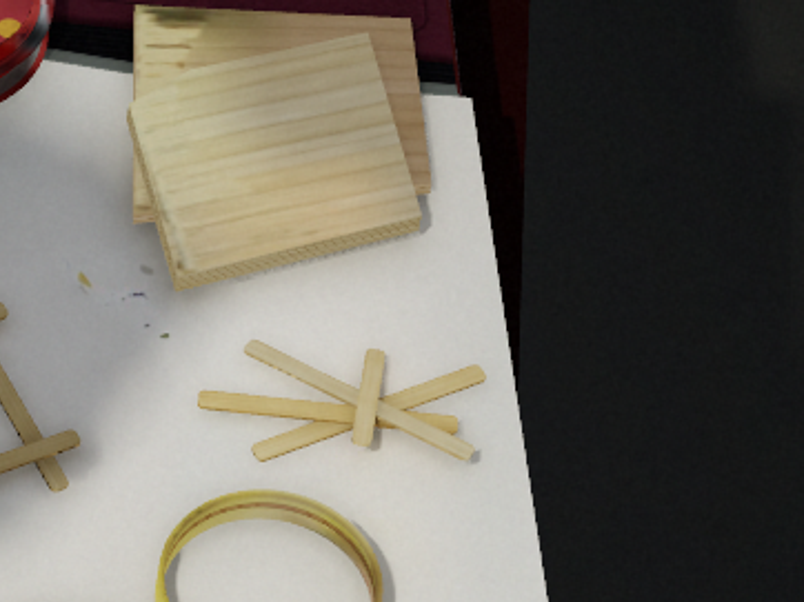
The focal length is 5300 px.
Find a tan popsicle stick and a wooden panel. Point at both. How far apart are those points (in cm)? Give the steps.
Tan popsicle stick: pixel (309, 412), depth ~ 228.8 cm
Wooden panel: pixel (329, 172), depth ~ 234.5 cm
Gap across the image ~ 11.0 cm
Depth gap = 234.5 - 228.8 = 5.7 cm
Total distance = sqrt(gap across the image**2 + depth gap**2) = sqrt(11.0**2 + 5.7**2) = 12.4 cm
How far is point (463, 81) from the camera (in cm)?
249.8
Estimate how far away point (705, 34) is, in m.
3.366
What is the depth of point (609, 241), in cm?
326.6
